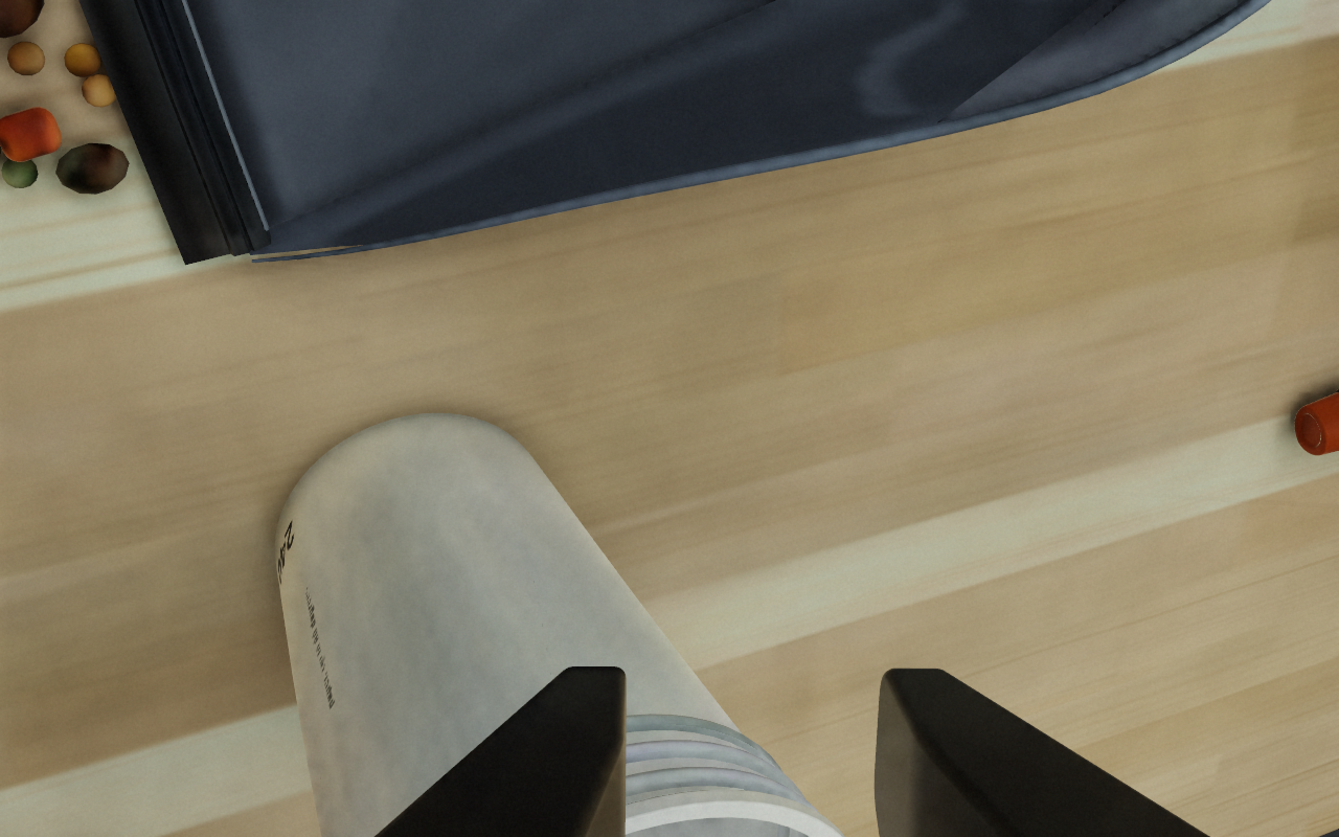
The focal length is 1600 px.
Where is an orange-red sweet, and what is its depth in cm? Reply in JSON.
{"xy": [20, 133], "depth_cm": 24.0}
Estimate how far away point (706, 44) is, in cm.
27.7
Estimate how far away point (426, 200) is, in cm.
26.2
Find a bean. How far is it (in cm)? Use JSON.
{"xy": [98, 163], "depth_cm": 24.8}
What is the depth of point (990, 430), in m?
0.37
